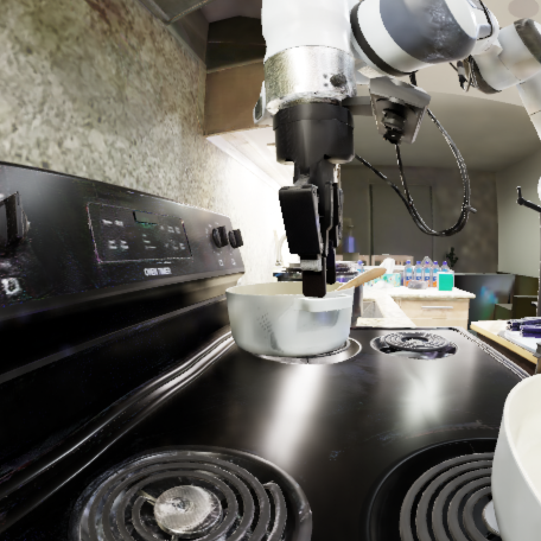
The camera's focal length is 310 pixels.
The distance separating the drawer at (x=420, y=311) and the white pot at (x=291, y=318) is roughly 153.7 cm.
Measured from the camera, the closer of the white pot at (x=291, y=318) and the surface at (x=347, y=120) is the surface at (x=347, y=120).
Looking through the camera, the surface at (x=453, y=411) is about 28.5 cm away.
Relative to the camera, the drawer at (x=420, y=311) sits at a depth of 172.2 cm.
